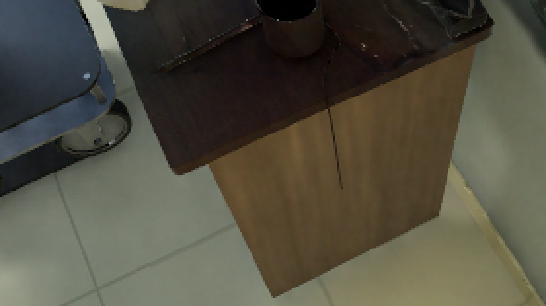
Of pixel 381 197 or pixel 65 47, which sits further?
pixel 65 47

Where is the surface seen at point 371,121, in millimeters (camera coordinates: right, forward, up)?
(145, 1105, 46)

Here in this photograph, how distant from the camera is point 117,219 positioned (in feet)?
5.75

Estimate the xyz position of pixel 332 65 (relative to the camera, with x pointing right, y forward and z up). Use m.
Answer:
(0.077, 0.971, 0.113)

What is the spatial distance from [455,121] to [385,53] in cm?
32.8

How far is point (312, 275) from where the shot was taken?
5.290 feet

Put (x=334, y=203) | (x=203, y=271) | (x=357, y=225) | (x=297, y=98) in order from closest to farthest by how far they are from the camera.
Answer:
1. (x=297, y=98)
2. (x=334, y=203)
3. (x=357, y=225)
4. (x=203, y=271)

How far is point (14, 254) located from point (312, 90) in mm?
1062

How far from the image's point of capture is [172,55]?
3.303ft

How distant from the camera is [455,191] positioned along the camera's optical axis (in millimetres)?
1678

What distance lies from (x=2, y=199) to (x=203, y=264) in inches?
20.47

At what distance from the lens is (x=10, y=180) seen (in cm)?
181.3

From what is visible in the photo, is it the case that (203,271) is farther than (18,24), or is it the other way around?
(203,271)

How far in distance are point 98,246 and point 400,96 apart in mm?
920

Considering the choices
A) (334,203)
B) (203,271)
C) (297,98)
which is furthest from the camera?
(203,271)

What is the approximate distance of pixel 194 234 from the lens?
171.1cm

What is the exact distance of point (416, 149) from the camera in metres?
1.27

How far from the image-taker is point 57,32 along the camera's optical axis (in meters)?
1.53

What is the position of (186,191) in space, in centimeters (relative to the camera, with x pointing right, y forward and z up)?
(-20.1, 176.0, -9.1)

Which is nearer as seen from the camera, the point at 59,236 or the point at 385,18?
the point at 385,18

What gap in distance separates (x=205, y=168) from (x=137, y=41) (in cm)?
78.0

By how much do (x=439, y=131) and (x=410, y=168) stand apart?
11.1cm

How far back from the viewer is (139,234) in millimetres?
1728
